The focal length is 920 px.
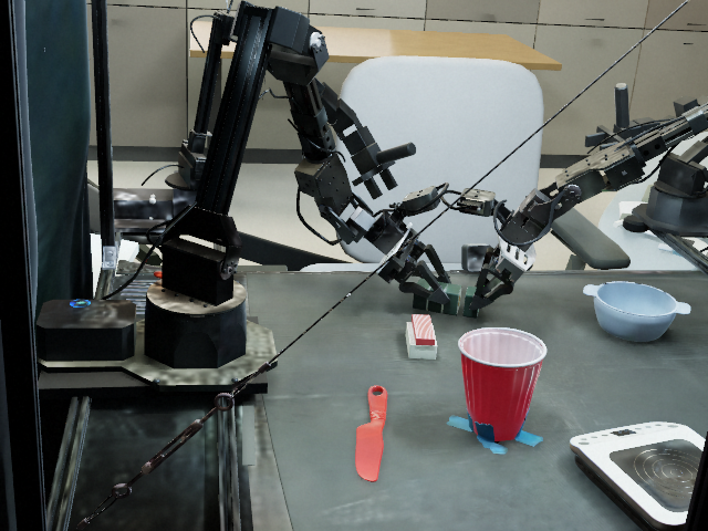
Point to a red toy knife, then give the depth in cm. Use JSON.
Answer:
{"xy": [367, 445], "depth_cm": 105.4}

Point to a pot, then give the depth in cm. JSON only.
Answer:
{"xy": [645, 305], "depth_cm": 142.1}

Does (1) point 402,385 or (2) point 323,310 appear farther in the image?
(2) point 323,310

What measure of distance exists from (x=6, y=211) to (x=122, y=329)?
0.484 m

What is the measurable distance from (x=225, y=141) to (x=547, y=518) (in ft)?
1.873

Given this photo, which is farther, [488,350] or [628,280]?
[628,280]

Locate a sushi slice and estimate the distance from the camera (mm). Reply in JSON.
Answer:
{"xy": [451, 306], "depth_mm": 1388}

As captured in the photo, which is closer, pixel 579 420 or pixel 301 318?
pixel 579 420

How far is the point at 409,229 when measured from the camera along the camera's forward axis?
54.78 inches

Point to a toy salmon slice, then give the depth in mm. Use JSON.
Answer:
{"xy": [422, 335], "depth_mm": 1253}

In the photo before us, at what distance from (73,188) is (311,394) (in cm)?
43.3

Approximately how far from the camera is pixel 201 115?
5.170 feet

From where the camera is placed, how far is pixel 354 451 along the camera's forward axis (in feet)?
3.427

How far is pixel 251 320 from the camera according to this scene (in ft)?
4.161

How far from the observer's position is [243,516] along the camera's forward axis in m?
0.929

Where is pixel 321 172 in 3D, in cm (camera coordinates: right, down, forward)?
(-4.6, -13.2, 129.9)

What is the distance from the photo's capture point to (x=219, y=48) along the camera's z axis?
5.062 ft

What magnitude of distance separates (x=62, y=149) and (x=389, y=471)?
58.7cm

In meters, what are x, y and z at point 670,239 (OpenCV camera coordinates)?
(0.600, -0.049, 1.738)

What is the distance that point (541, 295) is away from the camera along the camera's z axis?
4.877 ft

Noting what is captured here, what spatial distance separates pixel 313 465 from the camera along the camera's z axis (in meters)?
1.016
